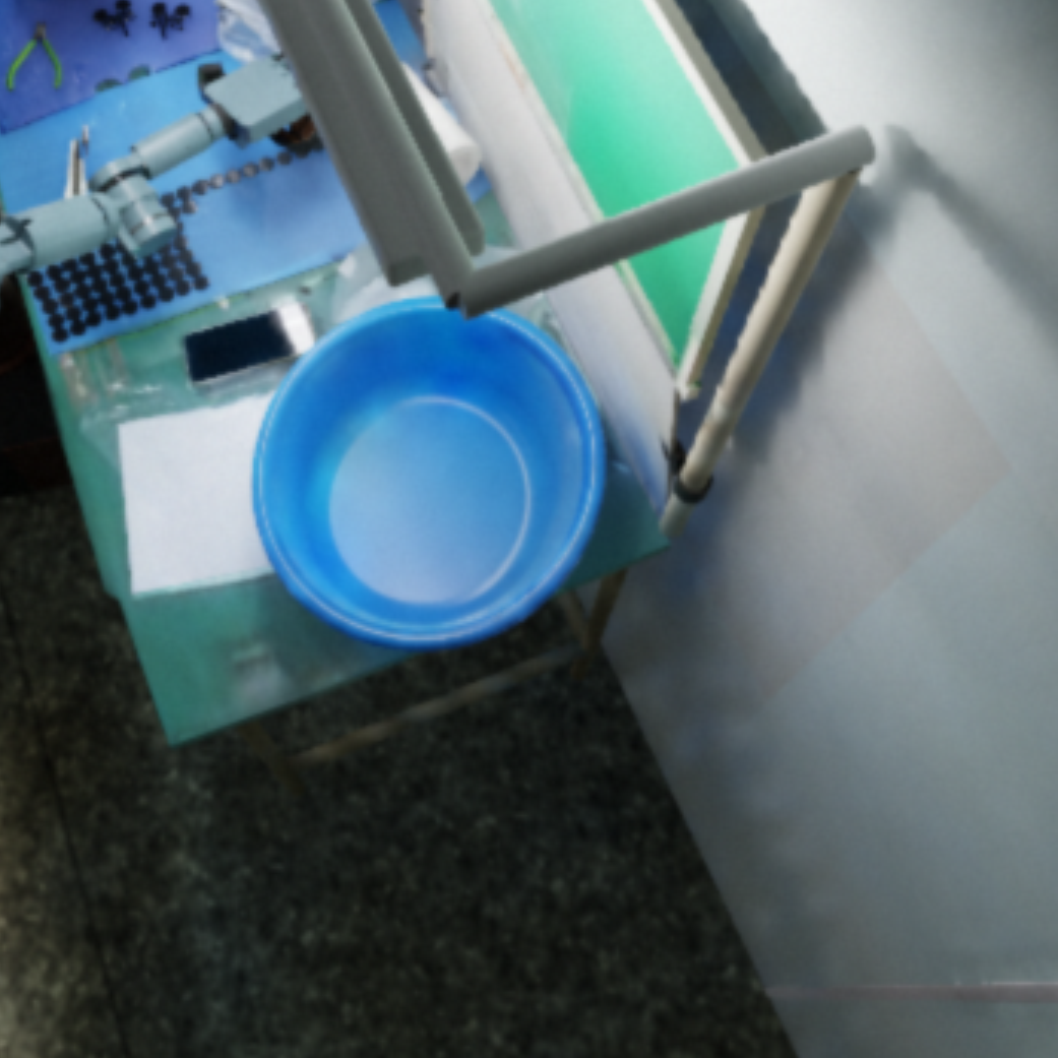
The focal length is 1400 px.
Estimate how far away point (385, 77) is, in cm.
96.3
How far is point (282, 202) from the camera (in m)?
1.85
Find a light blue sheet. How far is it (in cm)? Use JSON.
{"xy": [236, 227], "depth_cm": 184.0}
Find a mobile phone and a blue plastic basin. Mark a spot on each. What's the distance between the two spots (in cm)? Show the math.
Mobile phone: pixel (208, 349), depth ≈ 175.7 cm
Blue plastic basin: pixel (376, 516), depth ≈ 165.2 cm
Offset in the image plane ≈ 28.6 cm
Depth offset = 175.7 - 165.2 = 10.5 cm
Distance = √(offset in the image plane² + depth offset²) = √(28.6² + 10.5²) = 30.5 cm
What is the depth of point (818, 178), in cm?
87.9
